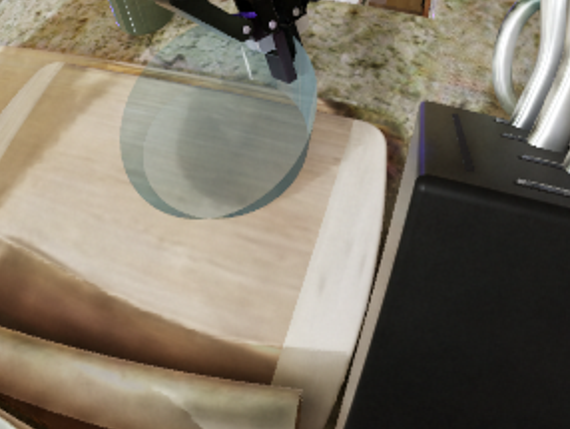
Is the black knife block located at x=505, y=308 farther from the camera than the long brown cylinder located at x=258, y=412, or is it the other way around? -> the long brown cylinder
Now determine: the spot at x=519, y=302 or the translucent bowl located at x=186, y=150, which is farther from the camera? -> the translucent bowl located at x=186, y=150
How far back from the lens is the spot at x=18, y=50? -> about 18.0in
In the actual world, the long brown cylinder located at x=258, y=412 is how far from the kitchen scissors located at x=507, y=90? -> about 8.1in
Camera-to-kitchen scissors located at x=507, y=90 range? -> about 8.5in
Estimate the real-world distance between the translucent bowl located at x=186, y=150 and the black knife block located at x=505, y=308. -> about 9.8in
